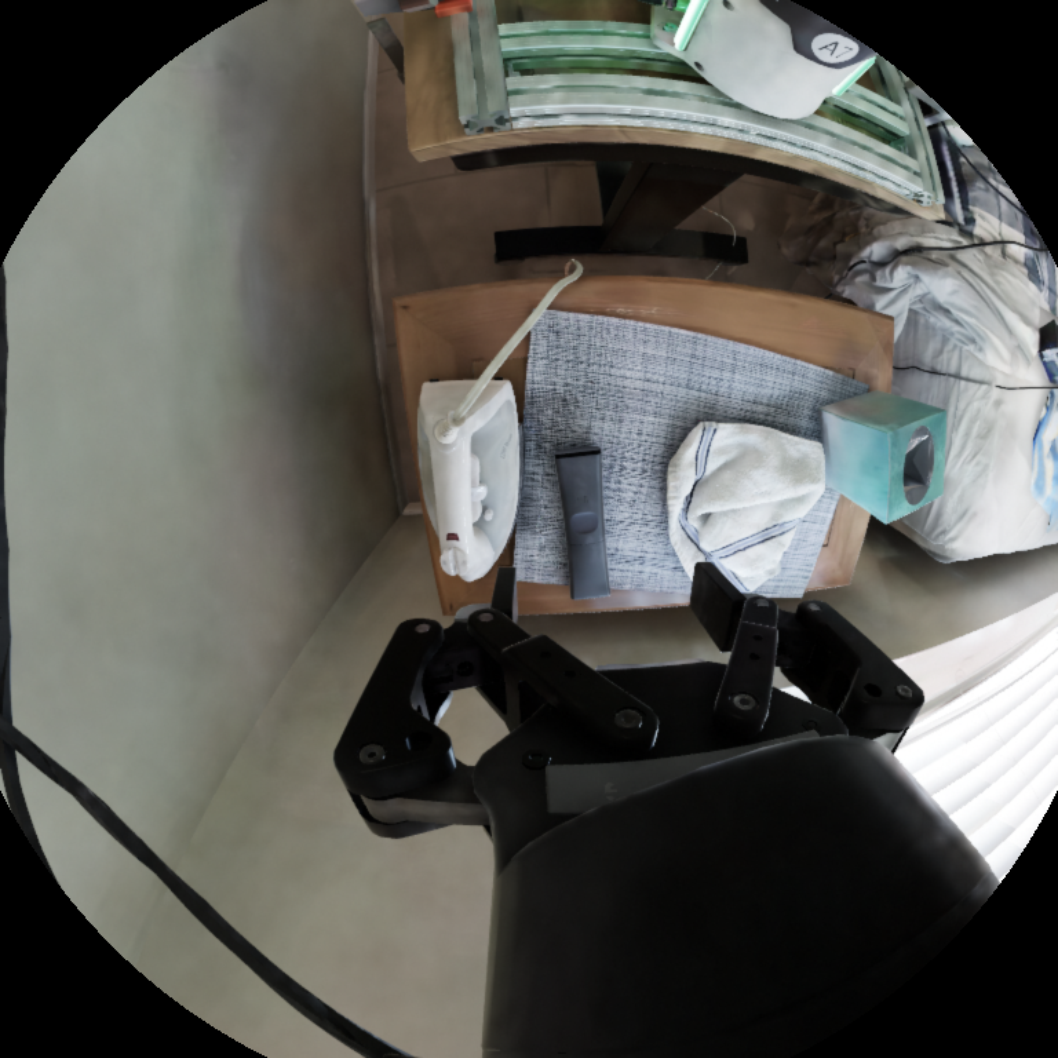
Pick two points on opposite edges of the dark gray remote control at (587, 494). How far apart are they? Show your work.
Physical size ≈ 4.8 cm
Opposite edges: (560, 496), (603, 494)
Apparent size = √((603 − 560)² + (496 − 494)²) = 43 px
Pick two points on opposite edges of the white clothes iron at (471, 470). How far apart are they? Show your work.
Physical size ≈ 21.0 cm
Opposite edges: (471, 380), (471, 581)
Apparent size = 581 − 380 = 201 px
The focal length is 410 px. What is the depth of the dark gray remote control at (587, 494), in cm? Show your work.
Depth = focal length × physical size ÷ apparent size = 410 × 4.8 ÷ 43 = 45.8 cm
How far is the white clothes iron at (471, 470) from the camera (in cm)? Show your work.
Depth = focal length × physical size ÷ apparent size = 410 × 21.0 ÷ 201 = 42.8 cm
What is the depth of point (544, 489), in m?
0.47
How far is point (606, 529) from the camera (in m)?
0.49
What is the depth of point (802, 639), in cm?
10.9
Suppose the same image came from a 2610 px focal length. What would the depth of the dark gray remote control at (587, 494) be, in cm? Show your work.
Depth = focal length × physical size ÷ apparent size = 2610 × 4.8 ÷ 43 = 291.3 cm
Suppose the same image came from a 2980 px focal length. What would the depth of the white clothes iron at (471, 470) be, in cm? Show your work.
Depth = focal length × physical size ÷ apparent size = 2980 × 21.0 ÷ 201 = 311.3 cm
